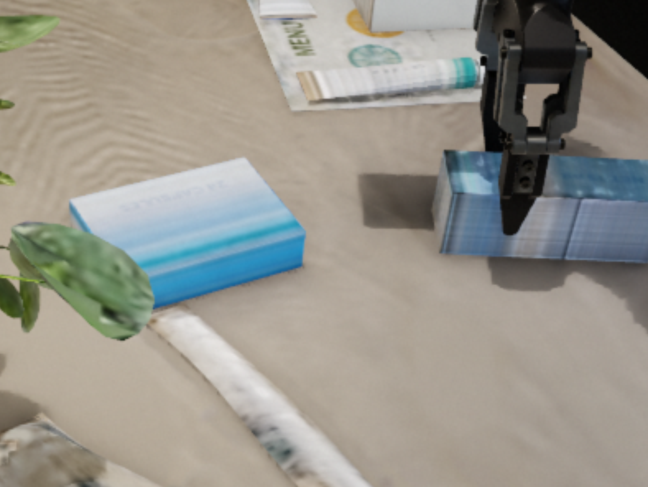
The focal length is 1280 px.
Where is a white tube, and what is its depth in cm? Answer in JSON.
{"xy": [342, 86], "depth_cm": 79.1}
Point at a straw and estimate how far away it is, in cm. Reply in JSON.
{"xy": [282, 428], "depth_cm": 58.2}
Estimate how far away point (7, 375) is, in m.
0.598
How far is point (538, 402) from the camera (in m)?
0.616
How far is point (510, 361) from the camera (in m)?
0.635
